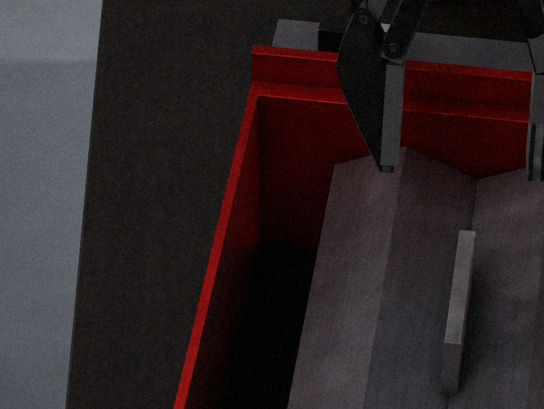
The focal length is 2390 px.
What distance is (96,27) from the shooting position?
2474 mm

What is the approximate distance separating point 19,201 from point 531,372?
4.896ft

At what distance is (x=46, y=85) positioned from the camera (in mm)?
2410

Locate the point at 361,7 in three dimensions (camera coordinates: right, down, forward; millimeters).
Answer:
(31, -68, 826)

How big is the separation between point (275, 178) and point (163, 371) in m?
0.105

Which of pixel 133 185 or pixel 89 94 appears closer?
pixel 133 185

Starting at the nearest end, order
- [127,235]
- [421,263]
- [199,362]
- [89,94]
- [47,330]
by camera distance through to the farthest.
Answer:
[199,362] → [421,263] → [127,235] → [47,330] → [89,94]

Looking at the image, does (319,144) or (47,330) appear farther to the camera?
(47,330)

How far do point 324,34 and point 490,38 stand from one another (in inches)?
8.58

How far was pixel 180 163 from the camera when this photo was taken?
108.5cm

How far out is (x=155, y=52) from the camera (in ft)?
3.740

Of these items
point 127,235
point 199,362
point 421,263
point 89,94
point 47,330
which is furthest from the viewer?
point 89,94

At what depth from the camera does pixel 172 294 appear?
3.368ft

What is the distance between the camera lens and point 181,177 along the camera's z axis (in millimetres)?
1078

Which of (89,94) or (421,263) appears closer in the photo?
(421,263)

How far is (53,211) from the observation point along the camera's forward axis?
2.281 meters

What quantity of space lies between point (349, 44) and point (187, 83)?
1.003 feet

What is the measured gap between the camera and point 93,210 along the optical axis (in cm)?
106.3

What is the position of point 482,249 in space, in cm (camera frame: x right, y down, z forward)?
(7.9, 1.7, 89.5)

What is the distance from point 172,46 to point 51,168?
1.193 m

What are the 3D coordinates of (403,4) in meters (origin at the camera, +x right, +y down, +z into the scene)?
(0.045, -0.069, 0.817)

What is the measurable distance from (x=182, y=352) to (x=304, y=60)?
0.157m

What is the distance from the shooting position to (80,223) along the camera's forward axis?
7.444 feet
